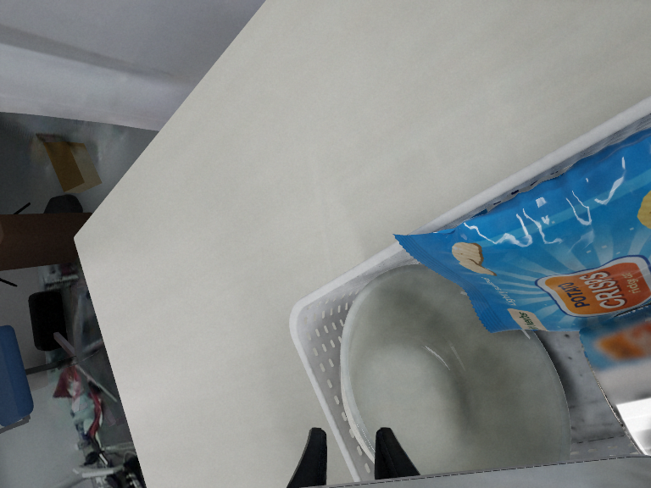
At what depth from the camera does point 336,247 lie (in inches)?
11.88

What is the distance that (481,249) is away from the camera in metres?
0.148

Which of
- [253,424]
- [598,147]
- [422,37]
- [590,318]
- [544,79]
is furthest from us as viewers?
[253,424]

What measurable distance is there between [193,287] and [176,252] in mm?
48

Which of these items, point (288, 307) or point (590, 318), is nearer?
point (590, 318)

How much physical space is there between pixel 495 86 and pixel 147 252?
16.56 inches

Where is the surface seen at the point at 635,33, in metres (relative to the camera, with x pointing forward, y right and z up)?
(0.185, 0.153, 0.104)

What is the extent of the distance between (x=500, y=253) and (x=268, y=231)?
233 mm

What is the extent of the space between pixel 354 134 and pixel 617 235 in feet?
0.627

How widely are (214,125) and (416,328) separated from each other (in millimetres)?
273

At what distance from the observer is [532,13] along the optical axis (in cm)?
20.9

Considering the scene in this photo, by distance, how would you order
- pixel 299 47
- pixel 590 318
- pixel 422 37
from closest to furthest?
pixel 590 318, pixel 422 37, pixel 299 47

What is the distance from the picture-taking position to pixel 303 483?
0.362 feet

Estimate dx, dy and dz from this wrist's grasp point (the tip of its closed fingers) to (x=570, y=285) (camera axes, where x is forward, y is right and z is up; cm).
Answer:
(1.3, 9.2, 6.1)

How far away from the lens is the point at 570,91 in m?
0.203

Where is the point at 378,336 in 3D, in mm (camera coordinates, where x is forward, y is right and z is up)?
(241, 34, -59)

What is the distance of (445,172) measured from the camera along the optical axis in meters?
0.246

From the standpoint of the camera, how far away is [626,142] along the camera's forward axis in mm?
121

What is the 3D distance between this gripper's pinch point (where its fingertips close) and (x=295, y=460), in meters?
0.248

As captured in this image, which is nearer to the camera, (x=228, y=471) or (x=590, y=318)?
(x=590, y=318)

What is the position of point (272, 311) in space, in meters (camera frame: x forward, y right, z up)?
(0.351, -0.049, -0.063)

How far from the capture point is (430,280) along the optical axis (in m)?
0.228

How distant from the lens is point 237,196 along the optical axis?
0.364 m

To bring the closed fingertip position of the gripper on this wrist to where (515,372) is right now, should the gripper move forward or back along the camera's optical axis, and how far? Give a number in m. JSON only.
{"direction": "forward", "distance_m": 0.079}

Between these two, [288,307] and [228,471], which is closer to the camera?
[288,307]

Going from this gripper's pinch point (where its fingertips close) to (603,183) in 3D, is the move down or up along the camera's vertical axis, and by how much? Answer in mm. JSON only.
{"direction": "up", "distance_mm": 98}

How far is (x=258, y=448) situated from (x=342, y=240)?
0.242 meters
